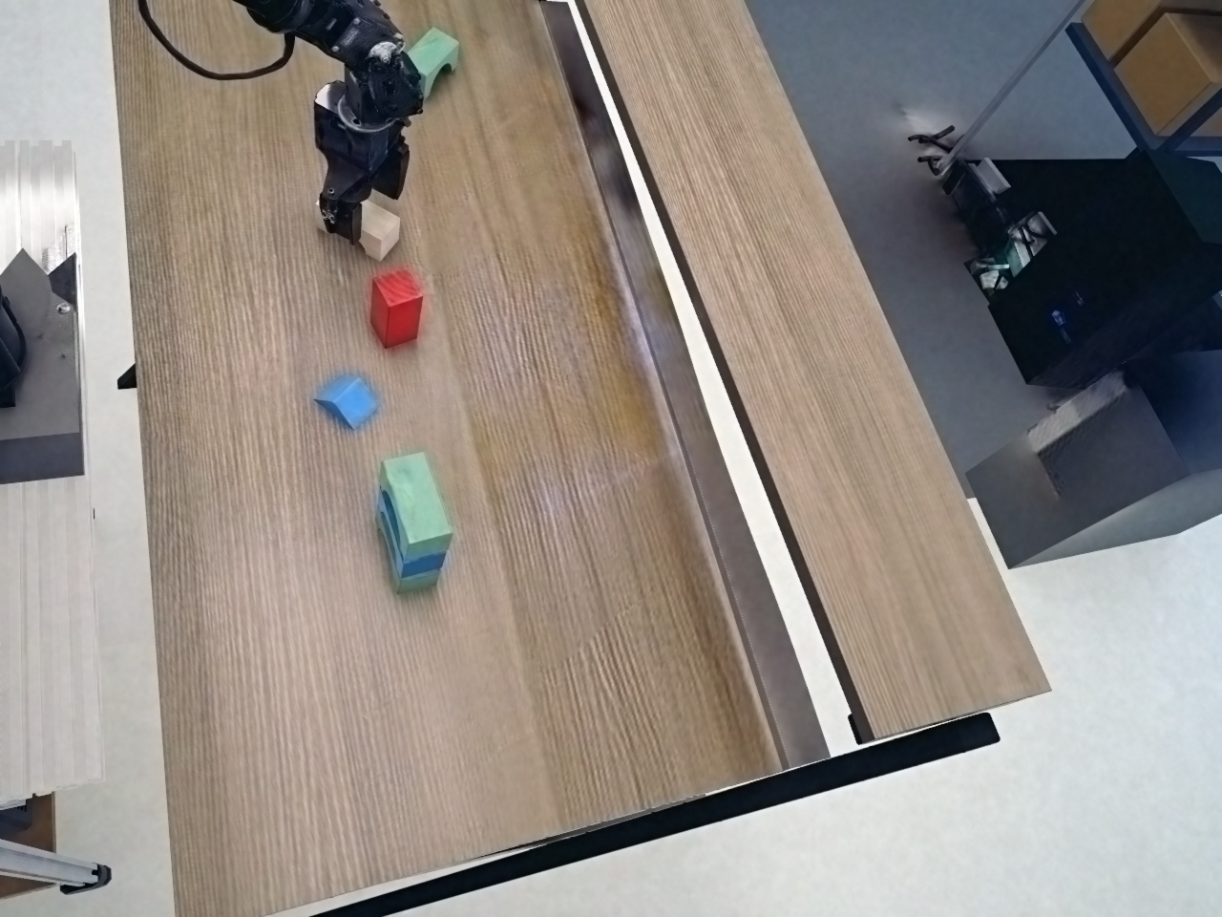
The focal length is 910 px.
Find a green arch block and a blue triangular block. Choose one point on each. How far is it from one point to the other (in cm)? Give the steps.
Green arch block: pixel (430, 524), depth ~ 57.5 cm
Blue triangular block: pixel (360, 401), depth ~ 68.8 cm
Offset across the image ~ 11.4 cm
Depth offset = 68.8 - 57.5 = 11.3 cm
Distance = sqrt(offset across the image**2 + depth offset**2) = sqrt(11.4**2 + 11.3**2) = 16.1 cm
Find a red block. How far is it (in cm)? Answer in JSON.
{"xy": [391, 296], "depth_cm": 68.0}
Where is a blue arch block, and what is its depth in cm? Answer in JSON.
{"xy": [436, 564], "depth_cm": 61.5}
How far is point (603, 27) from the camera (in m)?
0.765
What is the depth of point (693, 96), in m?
0.756
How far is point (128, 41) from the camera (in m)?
0.794
